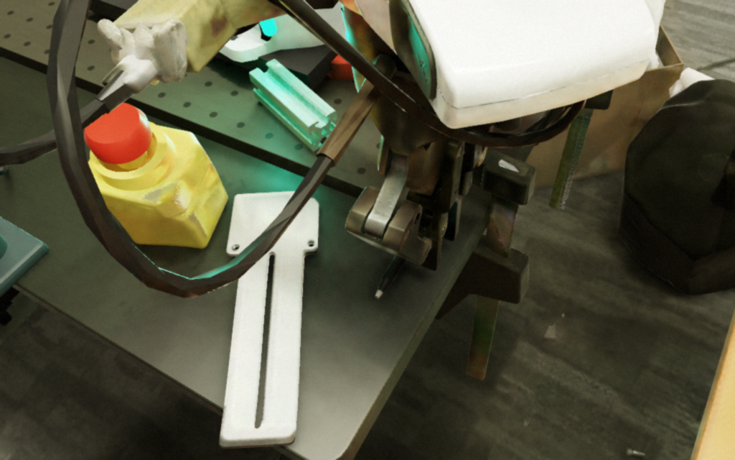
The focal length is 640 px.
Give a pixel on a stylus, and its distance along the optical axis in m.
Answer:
(391,277), 0.384 m

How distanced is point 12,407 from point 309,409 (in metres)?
1.080

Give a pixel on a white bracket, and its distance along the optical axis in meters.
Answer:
(280, 370), 0.356 meters

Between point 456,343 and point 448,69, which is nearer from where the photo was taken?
point 448,69

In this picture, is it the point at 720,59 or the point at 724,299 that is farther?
the point at 720,59

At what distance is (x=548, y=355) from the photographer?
1.170 m

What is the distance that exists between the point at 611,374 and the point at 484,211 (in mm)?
850

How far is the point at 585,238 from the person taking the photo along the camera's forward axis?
1315mm

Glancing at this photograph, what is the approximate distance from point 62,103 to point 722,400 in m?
0.249

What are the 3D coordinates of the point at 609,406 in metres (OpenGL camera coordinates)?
(0.419, -0.304, -1.105)

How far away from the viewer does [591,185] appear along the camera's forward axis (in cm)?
139.6

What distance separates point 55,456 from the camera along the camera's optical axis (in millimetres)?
1129

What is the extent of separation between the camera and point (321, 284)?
392 mm

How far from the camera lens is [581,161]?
1.363m

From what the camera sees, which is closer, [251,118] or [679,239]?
[251,118]

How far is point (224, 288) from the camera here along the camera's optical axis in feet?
1.300

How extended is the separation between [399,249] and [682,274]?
102.3cm

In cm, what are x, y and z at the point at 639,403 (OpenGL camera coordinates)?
(46.9, -29.9, -110.4)

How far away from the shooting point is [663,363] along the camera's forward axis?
114.4 cm
